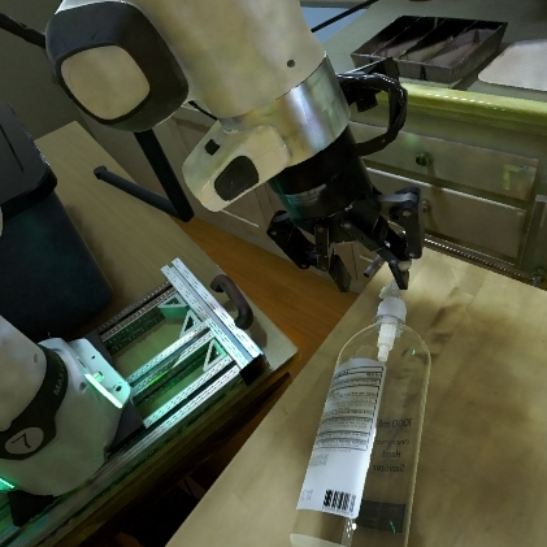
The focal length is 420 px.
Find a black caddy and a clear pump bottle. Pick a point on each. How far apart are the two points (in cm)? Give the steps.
Black caddy: pixel (421, 59), depth ~ 94.8 cm
Clear pump bottle: pixel (363, 439), depth ~ 32.8 cm
Gap across the image ~ 61.1 cm
Depth gap = 94.8 - 32.8 = 62.0 cm
Straight-line distance = sqrt(gap across the image**2 + depth gap**2) = sqrt(61.1**2 + 62.0**2) = 87.0 cm
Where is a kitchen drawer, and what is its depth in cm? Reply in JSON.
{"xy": [445, 163], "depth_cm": 94.8}
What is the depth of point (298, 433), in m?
0.423
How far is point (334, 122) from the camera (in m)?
0.282
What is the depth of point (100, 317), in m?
0.758
